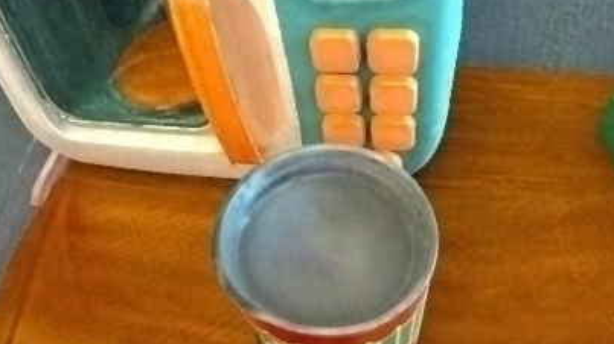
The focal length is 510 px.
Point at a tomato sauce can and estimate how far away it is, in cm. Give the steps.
Pixel: (328, 222)
Opposite edges: (231, 298), (437, 230)
Span in the image = √((437 - 231)² + (298 - 230)²) = 217 px
Physical span ≈ 6.3 cm
Distance = focal length · physical span / span in the image = 510 · 6.3 / 217 = 14.8 cm
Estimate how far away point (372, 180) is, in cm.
17.2
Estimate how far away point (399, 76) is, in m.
0.19
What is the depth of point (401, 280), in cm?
14.6
